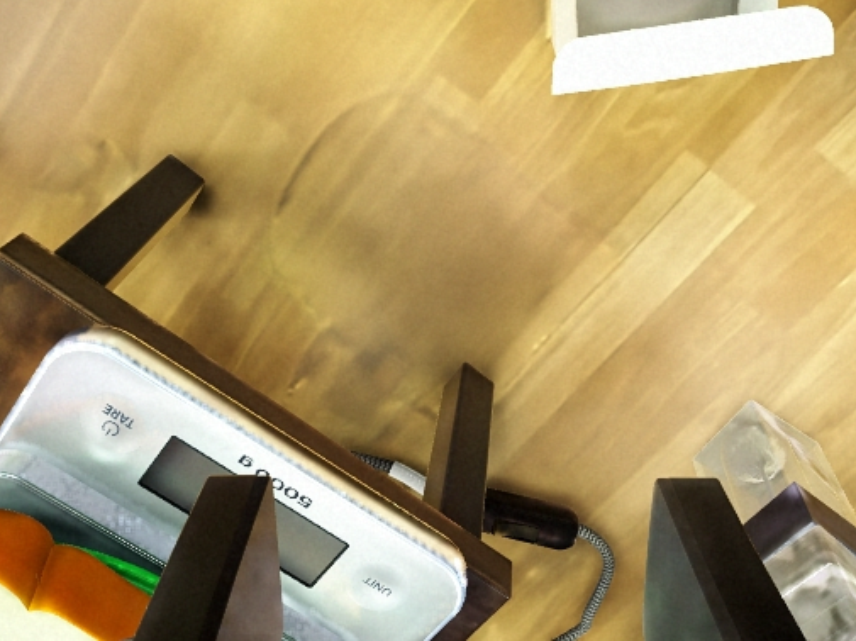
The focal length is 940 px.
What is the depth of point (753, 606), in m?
0.08
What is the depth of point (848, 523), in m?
0.38
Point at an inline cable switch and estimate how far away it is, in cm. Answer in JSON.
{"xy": [561, 531], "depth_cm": 46.4}
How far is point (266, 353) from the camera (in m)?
0.45
